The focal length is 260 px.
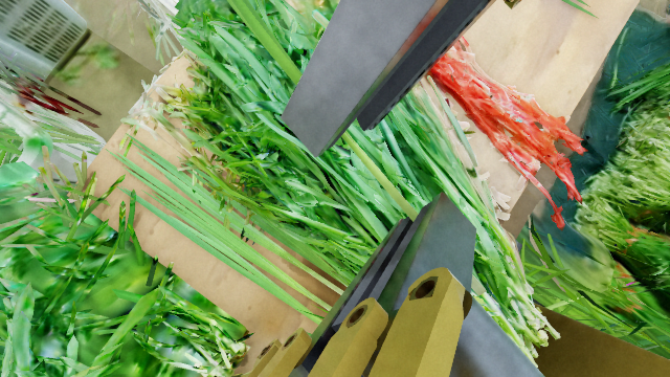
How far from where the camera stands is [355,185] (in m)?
0.21

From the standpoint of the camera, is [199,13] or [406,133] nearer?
[406,133]

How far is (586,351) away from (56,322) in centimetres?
66.8

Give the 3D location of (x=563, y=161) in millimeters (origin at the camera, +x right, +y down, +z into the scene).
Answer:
(291, -34, 330)

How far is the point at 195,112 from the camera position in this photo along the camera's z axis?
0.32 metres

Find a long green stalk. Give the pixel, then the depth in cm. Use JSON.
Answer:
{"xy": [245, 10], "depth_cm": 12.9}

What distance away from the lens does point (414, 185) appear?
21.7 cm

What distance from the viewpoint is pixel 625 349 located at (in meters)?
0.37

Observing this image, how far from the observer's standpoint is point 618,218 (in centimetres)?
67.3

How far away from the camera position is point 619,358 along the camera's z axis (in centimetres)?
36.7

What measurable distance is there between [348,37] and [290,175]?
7.39 inches

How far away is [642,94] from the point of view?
2.583 ft

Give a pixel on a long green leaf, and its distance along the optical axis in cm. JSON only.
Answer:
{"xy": [221, 231], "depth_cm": 30.3}

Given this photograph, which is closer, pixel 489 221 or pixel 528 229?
pixel 489 221

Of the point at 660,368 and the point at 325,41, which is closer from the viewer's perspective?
the point at 325,41

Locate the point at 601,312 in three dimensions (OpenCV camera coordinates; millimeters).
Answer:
(609, 284, 595)

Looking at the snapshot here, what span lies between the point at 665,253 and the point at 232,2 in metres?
1.04

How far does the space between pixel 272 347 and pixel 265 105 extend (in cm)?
19.6

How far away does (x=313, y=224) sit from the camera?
23.9 centimetres
